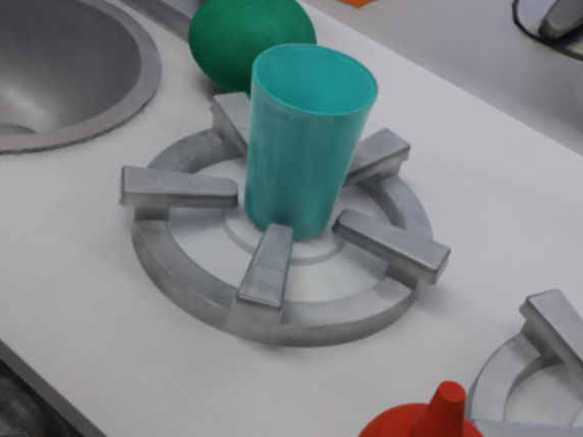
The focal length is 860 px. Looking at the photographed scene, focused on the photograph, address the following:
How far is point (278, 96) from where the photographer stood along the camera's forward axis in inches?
13.97

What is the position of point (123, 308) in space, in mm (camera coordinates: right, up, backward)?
(-64, -34, -331)

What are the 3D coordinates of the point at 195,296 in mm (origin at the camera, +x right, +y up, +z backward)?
(-36, -30, -328)

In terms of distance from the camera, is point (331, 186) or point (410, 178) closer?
point (331, 186)

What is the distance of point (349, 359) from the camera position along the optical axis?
1.088ft

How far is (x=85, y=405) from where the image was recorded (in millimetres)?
296

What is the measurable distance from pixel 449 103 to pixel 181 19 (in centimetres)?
15.7

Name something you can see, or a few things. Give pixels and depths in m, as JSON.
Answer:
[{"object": "stove knob", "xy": [7, 418], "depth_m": 0.330}, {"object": "teal cup", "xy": [314, 159], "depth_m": 0.326}, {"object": "gray sink bowl", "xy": [24, 71], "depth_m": 0.510}]

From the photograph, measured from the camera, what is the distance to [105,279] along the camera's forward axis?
1.118ft

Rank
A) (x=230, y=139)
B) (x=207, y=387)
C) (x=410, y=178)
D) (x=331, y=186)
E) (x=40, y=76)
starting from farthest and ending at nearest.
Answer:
(x=40, y=76) > (x=410, y=178) > (x=230, y=139) > (x=331, y=186) > (x=207, y=387)

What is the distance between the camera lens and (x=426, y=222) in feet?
1.261

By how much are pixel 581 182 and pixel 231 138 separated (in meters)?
0.188

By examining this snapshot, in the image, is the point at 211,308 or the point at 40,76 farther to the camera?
the point at 40,76

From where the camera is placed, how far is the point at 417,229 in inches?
14.93

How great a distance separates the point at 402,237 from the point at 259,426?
0.100m

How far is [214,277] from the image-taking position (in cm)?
33.5

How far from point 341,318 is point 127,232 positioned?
0.327 ft

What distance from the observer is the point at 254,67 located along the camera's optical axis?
1.067 feet
